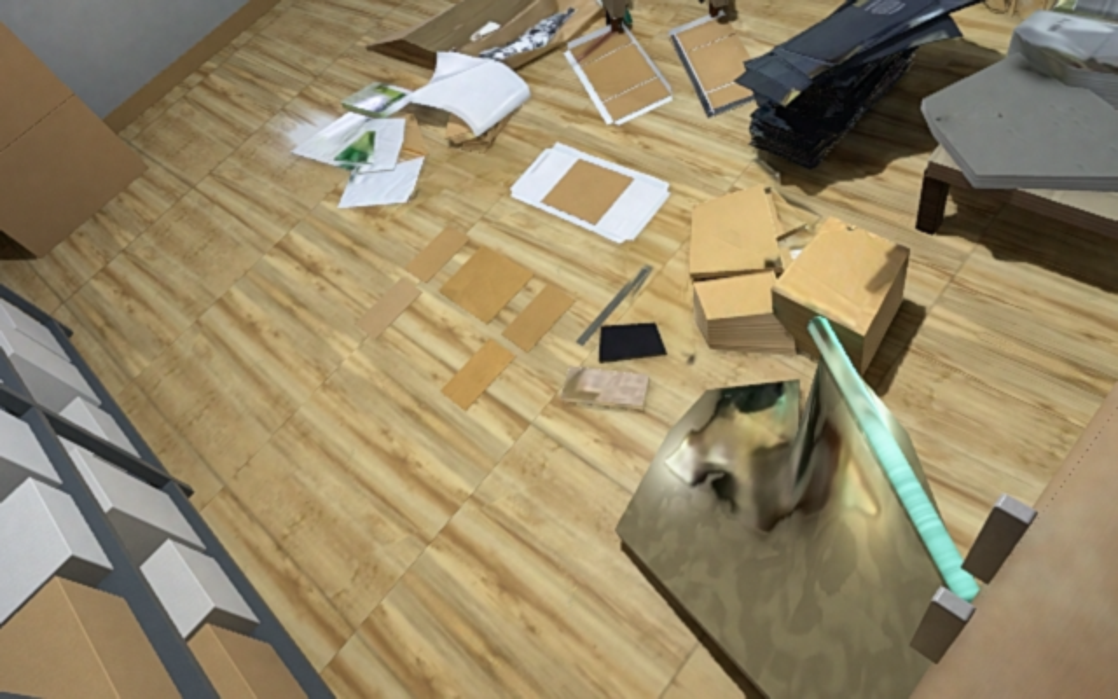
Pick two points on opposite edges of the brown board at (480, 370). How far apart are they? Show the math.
Actual span ≈ 19.1 cm
Opposite edges: (452, 401), (502, 347)
Span in pixels = √((502 − 452)² + (401 − 347)²) = 74 px
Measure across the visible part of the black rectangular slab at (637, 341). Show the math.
Actual span ≈ 15.4 cm
Opposite edges: (599, 344), (662, 340)
Span in pixels = √((662 − 599)² + (344 − 340)²) = 63 px
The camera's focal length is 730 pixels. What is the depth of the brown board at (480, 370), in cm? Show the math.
Depth = focal length × actual span ÷ span in pixels = 730 × 19.1 ÷ 74 = 188.4 cm
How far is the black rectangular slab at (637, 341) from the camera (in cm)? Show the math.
Depth = focal length × actual span ÷ span in pixels = 730 × 15.4 ÷ 63 = 178.4 cm
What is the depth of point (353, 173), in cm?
247.5
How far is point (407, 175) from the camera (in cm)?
238.6
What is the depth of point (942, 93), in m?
1.59
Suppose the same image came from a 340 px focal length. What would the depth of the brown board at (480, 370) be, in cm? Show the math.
Depth = focal length × actual span ÷ span in pixels = 340 × 19.1 ÷ 74 = 87.8 cm
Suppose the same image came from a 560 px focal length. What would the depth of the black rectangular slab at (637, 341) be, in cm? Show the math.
Depth = focal length × actual span ÷ span in pixels = 560 × 15.4 ÷ 63 = 136.9 cm
